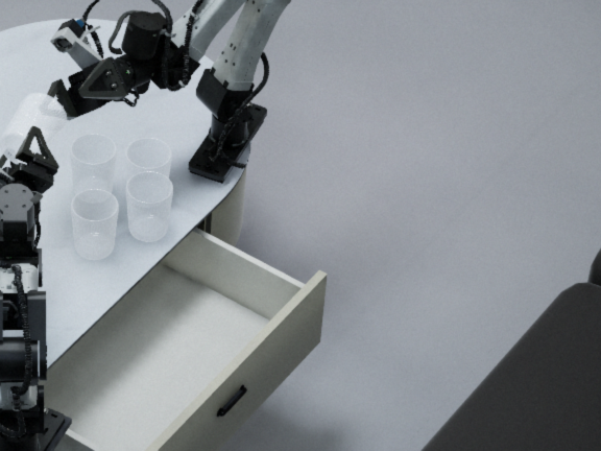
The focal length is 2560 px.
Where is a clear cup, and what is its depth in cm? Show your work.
Position in the image: (137, 162)
Edges: (125, 160), (171, 156)
Apparent size = sqrt((171 - 125)**2 + (160 - 156)**2) = 46 px
True size ~ 7.9 cm
Distance from the camera = focal length * true size / apparent size = 2560 * 7.9 / 46 = 439.7 cm
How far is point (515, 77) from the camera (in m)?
5.246
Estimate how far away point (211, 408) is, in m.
4.133
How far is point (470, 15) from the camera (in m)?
5.382
